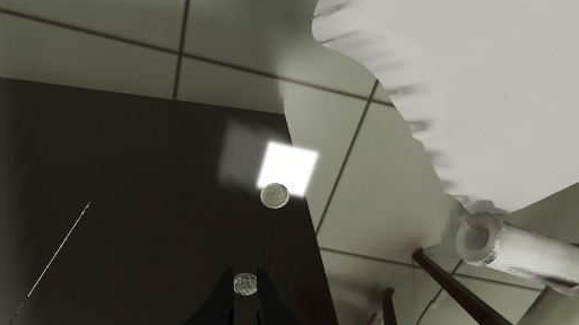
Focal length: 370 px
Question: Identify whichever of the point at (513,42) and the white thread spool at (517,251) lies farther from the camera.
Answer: the white thread spool at (517,251)

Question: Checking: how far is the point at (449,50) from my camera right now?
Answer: about 12.2 centimeters

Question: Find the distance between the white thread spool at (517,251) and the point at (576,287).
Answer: about 3.5 centimeters

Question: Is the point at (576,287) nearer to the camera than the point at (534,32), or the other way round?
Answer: the point at (534,32)

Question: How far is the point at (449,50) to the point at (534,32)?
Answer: about 2.4 centimeters

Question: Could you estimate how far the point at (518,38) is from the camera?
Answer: about 12.3 centimeters

